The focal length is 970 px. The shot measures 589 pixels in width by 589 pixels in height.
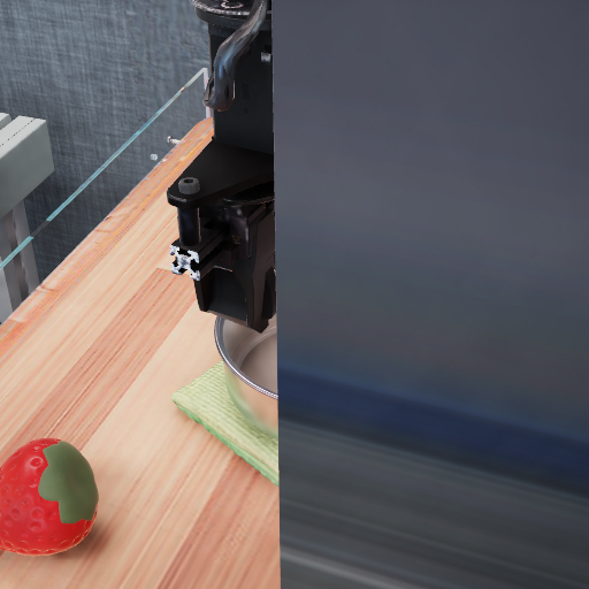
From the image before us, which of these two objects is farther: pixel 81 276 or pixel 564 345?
pixel 81 276

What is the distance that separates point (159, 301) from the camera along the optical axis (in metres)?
0.472

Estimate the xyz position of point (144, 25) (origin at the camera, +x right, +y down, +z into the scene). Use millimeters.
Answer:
(-108, -193, 694)

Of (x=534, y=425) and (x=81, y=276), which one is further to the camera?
(x=81, y=276)

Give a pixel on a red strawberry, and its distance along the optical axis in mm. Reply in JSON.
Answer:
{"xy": [36, 486], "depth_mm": 327}

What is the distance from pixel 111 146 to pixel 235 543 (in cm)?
48.0

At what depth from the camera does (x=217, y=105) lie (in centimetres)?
26.7

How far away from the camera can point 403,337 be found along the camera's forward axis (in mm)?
180

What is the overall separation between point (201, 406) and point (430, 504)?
0.690 feet

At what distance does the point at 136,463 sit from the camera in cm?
38.6

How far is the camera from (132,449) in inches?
15.44

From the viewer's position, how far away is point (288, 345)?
0.192 m

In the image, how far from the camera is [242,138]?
30.4 centimetres

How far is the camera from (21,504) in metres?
0.326

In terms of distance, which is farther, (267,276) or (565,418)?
(267,276)

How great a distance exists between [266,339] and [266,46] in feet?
0.590

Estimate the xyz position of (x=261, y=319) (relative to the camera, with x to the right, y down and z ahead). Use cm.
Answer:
(-1.1, 0.9, 33.3)

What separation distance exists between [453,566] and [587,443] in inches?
1.95
